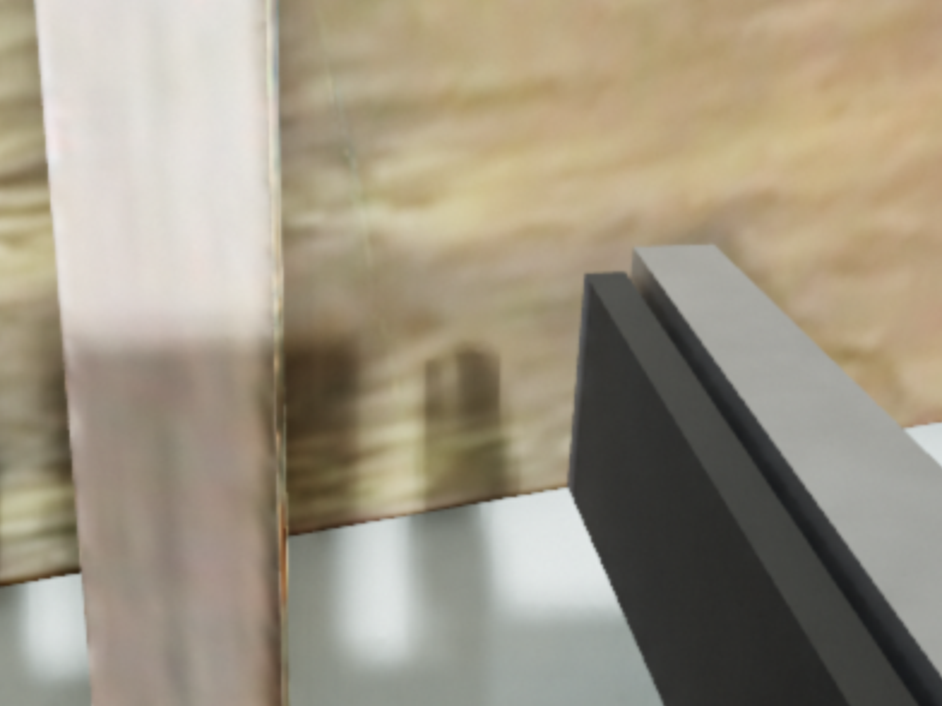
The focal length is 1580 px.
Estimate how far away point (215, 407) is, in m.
0.148
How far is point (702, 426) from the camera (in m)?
0.063
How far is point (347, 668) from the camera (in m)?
0.201
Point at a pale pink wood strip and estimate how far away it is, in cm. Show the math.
Location: (150, 66)
Edge pixels: (67, 392), (275, 386)
Apparent size = √((275 - 67)² + (392 - 386)²) = 208 px
Actual size ≈ 1.9 cm
Distance from the camera = focal length · actual size / apparent size = 1580 · 1.9 / 208 = 14.4 cm
